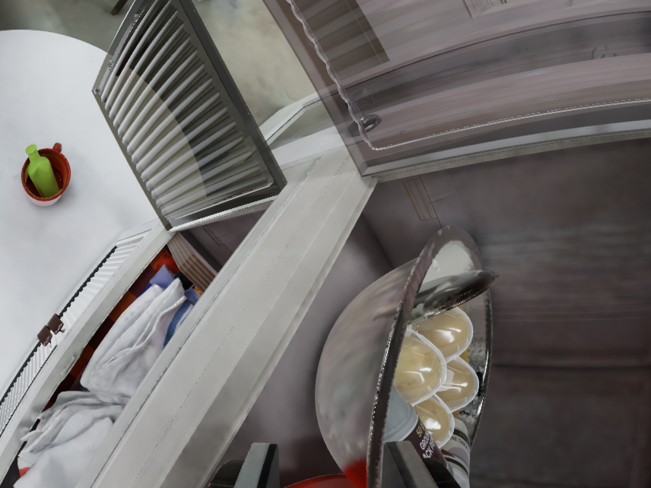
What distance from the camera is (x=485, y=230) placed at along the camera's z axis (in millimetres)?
215

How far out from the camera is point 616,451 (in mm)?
179

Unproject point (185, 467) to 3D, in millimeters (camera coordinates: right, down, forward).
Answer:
(-47, 76, 87)

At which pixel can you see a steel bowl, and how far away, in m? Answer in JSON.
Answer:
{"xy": [362, 358], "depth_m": 0.142}

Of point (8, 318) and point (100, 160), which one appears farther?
point (100, 160)

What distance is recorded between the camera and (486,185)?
0.623ft

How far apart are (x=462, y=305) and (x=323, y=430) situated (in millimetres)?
155

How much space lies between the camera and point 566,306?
224 mm

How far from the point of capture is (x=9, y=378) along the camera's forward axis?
362 millimetres

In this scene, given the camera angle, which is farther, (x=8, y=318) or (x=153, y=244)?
(x=8, y=318)

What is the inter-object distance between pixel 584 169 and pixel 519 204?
0.164ft

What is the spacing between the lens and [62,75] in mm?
465

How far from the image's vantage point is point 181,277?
325 millimetres

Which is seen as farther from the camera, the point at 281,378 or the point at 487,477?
the point at 487,477

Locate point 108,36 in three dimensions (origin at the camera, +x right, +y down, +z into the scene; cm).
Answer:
(-100.4, -98.8, 110.6)

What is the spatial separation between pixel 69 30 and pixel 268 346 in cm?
172.7

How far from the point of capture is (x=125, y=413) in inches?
4.72

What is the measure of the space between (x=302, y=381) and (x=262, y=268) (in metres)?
0.09
